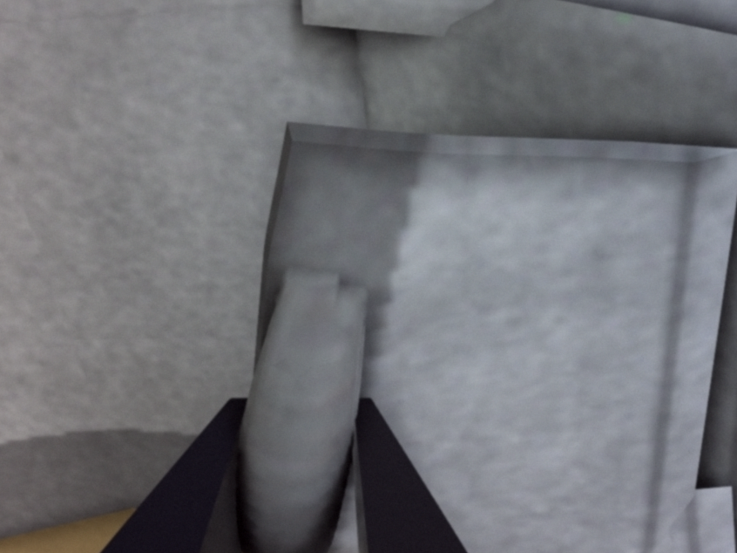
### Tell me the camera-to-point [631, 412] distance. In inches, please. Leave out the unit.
5.8

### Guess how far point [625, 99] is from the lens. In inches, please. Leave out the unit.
5.5

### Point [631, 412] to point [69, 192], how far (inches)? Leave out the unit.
4.3

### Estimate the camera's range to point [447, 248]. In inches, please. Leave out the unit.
5.1

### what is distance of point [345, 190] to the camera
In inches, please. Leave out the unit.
5.0

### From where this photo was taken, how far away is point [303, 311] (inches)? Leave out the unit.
4.9

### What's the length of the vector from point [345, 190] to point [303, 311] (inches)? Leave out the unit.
0.6

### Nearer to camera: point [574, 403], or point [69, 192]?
point [574, 403]

